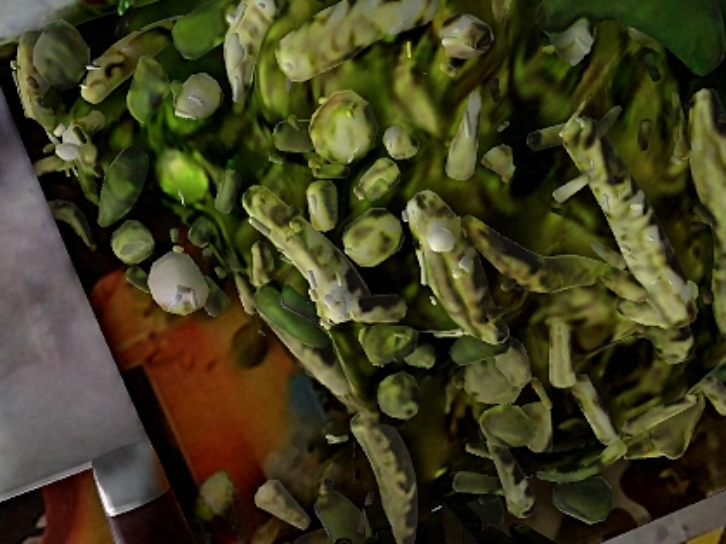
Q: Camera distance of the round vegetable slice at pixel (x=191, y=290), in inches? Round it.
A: approx. 7 in
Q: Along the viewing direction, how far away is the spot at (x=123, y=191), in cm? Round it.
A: approx. 18 cm
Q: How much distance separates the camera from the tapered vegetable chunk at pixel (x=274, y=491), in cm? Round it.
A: approx. 19 cm
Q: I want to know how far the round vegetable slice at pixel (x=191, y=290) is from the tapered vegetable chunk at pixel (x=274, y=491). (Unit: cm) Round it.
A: approx. 9 cm
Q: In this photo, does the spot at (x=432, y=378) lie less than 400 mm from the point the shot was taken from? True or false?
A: true
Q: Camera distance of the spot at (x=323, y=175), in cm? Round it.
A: approx. 17 cm
